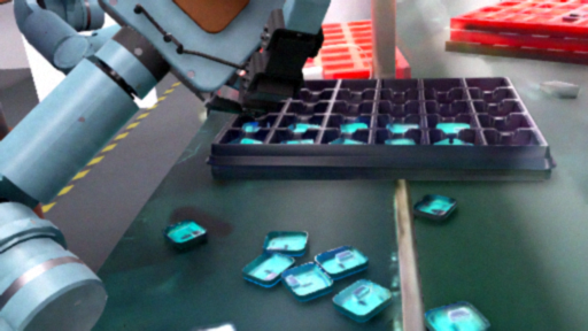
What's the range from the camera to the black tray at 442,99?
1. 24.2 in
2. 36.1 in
2. 36.1 in

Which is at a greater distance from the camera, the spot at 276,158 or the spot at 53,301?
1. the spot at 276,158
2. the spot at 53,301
1. the spot at 276,158

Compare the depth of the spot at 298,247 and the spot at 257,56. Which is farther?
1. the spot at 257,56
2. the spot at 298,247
2. the spot at 298,247

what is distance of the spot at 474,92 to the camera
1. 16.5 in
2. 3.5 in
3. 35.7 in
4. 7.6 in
3. 35.7 in

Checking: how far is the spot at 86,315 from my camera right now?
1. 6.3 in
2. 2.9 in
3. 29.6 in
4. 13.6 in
4. 13.6 in

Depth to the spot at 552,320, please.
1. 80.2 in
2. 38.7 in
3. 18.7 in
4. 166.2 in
3. 18.7 in

